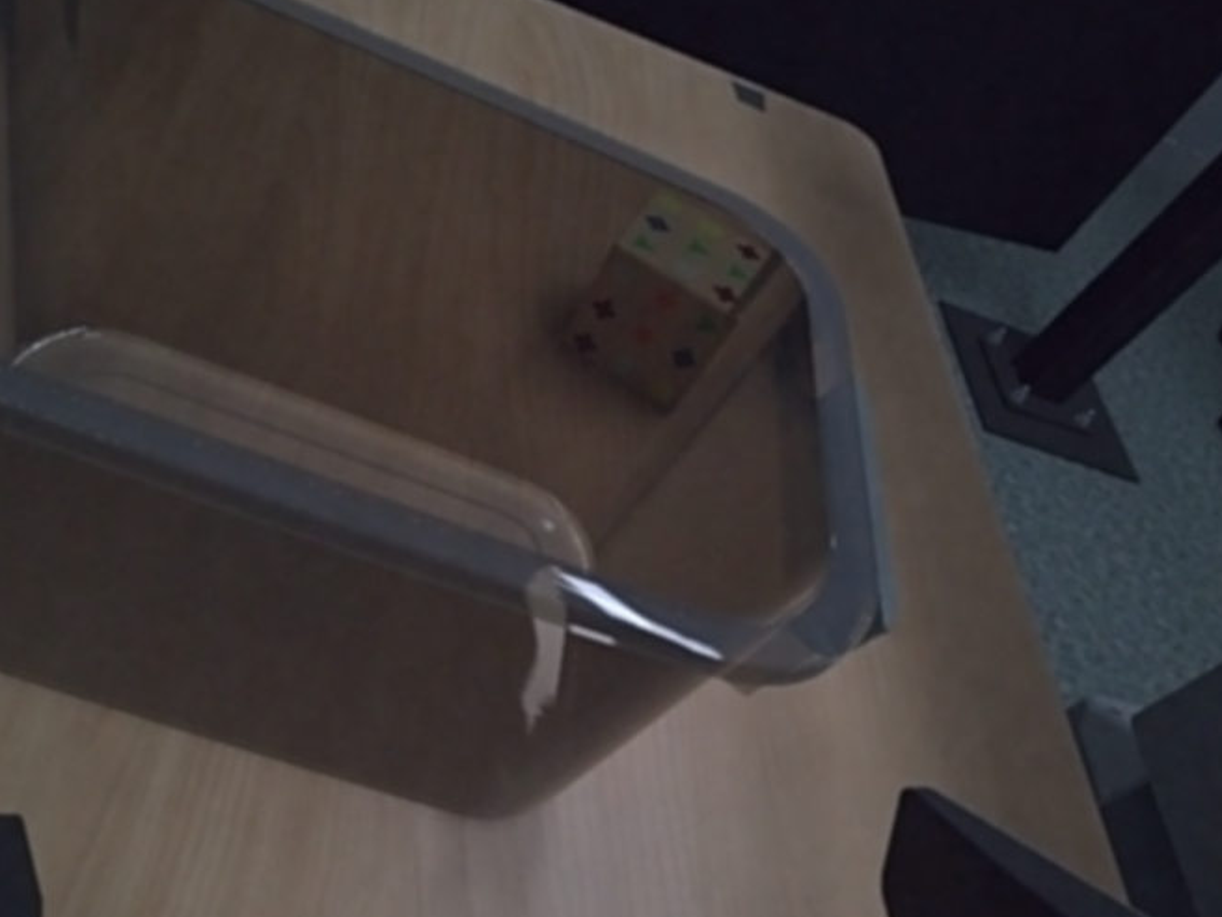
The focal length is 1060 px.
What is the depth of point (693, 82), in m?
0.653
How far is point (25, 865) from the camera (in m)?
0.106
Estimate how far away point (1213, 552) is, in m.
1.700
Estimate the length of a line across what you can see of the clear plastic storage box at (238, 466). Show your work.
Physical size ≈ 18.9 cm
Opposite edges: (132, 715), (417, 50)
Apparent size = sqrt((417 - 132)^2 + (715 - 50)^2) = 723 px
